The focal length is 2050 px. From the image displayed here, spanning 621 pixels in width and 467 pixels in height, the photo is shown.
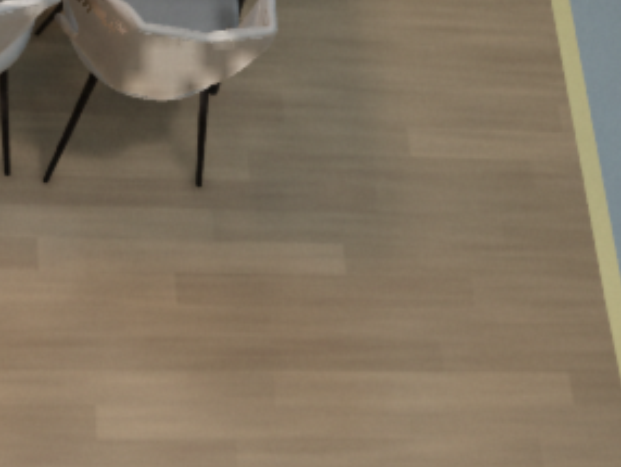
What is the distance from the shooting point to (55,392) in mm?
4943

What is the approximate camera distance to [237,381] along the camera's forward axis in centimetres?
509.2

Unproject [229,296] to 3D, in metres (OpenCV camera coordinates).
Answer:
(-0.205, 0.159, 5.182)

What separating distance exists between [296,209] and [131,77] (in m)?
0.828

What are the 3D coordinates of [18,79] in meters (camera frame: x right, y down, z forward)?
(-0.753, -0.398, 5.271)

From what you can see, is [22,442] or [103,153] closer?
[22,442]

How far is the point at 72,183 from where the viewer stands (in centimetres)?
519.0

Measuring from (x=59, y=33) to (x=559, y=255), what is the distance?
1452mm

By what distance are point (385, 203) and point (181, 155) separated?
558 millimetres

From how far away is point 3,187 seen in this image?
5130mm

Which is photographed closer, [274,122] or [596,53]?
[274,122]

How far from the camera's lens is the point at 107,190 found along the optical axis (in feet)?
17.094

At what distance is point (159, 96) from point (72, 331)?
25.40 inches

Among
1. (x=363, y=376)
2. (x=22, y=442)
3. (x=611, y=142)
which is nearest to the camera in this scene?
(x=22, y=442)

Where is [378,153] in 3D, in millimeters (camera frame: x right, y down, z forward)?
(182, -214, 5486)

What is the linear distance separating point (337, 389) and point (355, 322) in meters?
0.194

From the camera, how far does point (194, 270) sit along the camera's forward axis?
17.012ft

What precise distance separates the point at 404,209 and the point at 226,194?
0.485 metres

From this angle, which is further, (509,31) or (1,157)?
(509,31)

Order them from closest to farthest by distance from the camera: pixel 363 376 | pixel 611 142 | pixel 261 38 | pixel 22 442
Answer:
pixel 261 38 → pixel 22 442 → pixel 363 376 → pixel 611 142

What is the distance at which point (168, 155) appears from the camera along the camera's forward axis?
5302mm

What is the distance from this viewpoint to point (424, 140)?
554.5 cm

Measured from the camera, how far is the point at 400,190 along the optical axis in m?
5.457
